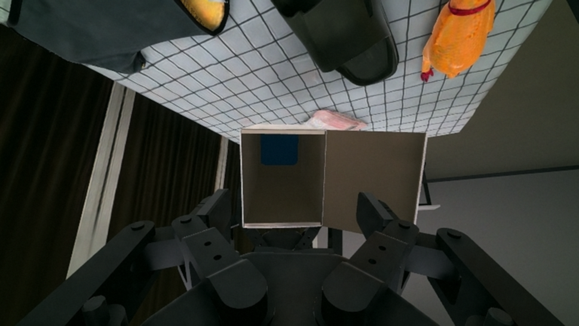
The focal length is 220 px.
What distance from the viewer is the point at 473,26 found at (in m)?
0.266

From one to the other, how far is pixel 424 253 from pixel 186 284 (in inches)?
4.03

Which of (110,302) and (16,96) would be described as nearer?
(110,302)

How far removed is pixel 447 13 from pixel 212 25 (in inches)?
12.05

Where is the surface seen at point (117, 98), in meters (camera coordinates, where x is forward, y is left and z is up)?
(0.617, 0.491, 0.184)

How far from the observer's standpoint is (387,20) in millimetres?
312

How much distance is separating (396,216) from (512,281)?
5.1 cm

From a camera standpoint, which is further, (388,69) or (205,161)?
(205,161)

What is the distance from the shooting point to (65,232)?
0.495 meters

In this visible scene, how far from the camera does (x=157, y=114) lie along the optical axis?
2.444 ft

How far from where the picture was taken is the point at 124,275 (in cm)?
7.6

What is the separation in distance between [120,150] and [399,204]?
693mm

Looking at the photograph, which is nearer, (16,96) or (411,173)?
(411,173)

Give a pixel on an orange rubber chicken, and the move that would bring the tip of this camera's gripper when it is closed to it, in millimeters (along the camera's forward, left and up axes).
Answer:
(450,39), offset (135, -210, 189)

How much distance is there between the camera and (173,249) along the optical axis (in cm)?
9.7

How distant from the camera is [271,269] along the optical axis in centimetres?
7.4

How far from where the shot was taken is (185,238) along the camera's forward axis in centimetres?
8.0

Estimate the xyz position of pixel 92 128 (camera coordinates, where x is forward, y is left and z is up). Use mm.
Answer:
(576, 524, 91)
